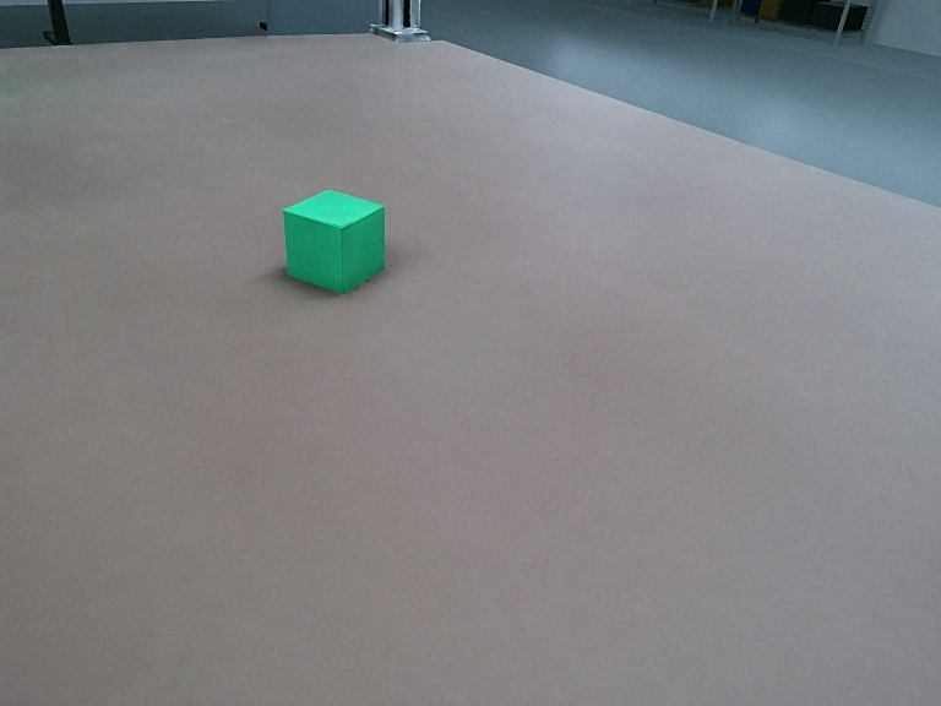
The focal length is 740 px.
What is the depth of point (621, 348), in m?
0.338
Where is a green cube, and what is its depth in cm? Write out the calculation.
Pixel: (351, 251)
Endpoints: (285, 242), (384, 242)
Apparent size = 384 − 285 = 99 px
Actual size ≈ 4.9 cm
Distance from the camera = focal length × actual size ÷ apparent size = 740 × 4.9 ÷ 99 = 36.6 cm
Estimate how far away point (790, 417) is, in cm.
30.2
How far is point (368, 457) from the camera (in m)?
0.263
